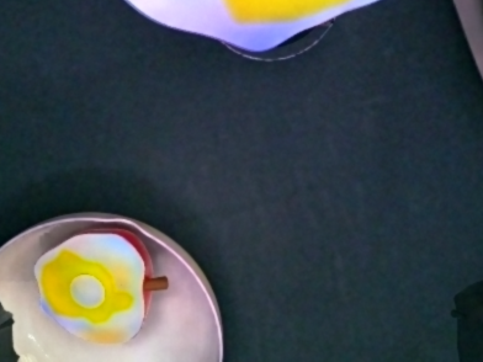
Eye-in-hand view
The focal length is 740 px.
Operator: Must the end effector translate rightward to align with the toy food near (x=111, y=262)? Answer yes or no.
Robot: no
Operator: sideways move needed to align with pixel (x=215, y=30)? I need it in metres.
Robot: left: 0.002 meters
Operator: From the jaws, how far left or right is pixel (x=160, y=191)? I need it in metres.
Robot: left: 0.033 meters
